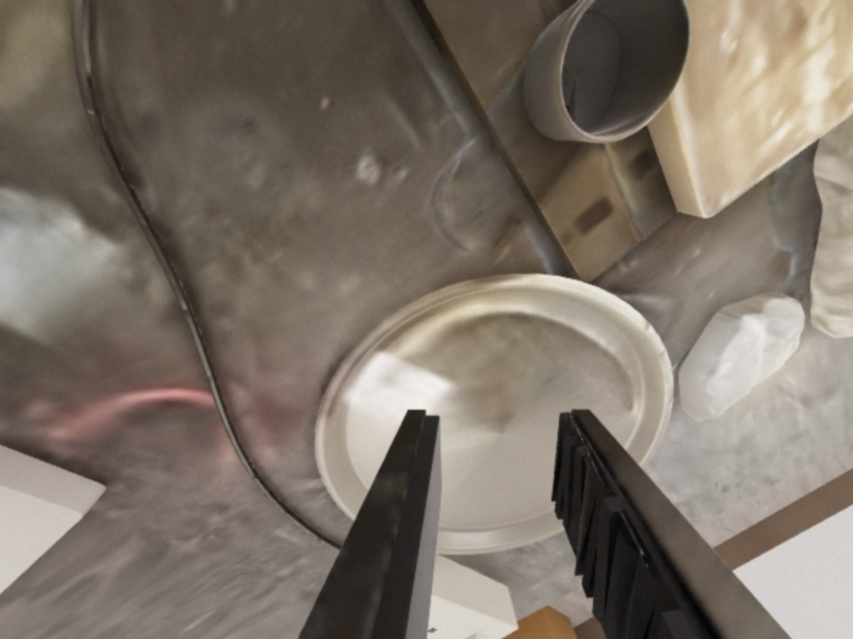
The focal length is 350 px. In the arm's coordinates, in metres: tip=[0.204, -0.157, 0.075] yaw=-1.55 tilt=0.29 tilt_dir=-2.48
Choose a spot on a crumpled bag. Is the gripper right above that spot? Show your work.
Crumpled bag: at (755, 329)
Where the gripper would land: (433, 266)
Error right in the picture ≈ 0.206 m
Error up in the picture ≈ -0.046 m
Picture right, in the arm's axes = (cos(yaw), sin(yaw)) = (cos(-1.55), sin(-1.55)) = (0.021, -1.000)
Picture up, in the arm's axes = (-sin(yaw), cos(yaw)) = (1.000, 0.021)
Move = error right × picture right + error up × picture up = 0.206 × (0.021, -1.000) + (-0.046) × (1.000, 0.021) = (-0.042, -0.207) m
Target = tip + move = (0.204, -0.157) + (-0.042, -0.207) = (0.162, -0.364) m
Distance to move = √((-0.042)² + (-0.207)²) = 0.211 m
Lined up (within 0.02 m)? 0.211 ≥ 0.02, so no
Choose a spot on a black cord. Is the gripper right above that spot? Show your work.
Black cord: at (97, 127)
Where the gripper would land: (433, 266)
Error right in the picture ≈ -0.133 m
Error up in the picture ≈ 0.065 m
Picture right, in the arm's axes = (cos(yaw), sin(yaw)) = (cos(-1.55), sin(-1.55)) = (0.021, -1.000)
Picture up, in the arm's axes = (-sin(yaw), cos(yaw)) = (1.000, 0.021)
Move = error right × picture right + error up × picture up = -0.133 × (0.021, -1.000) + 0.065 × (1.000, 0.021) = (0.062, 0.134) m
Target = tip + move = (0.204, -0.157) + (0.062, 0.134) = (0.266, -0.023) m
Distance to move = √(0.062² + 0.134²) = 0.148 m
Lined up (within 0.02 m)? 0.148 ≥ 0.02, so no
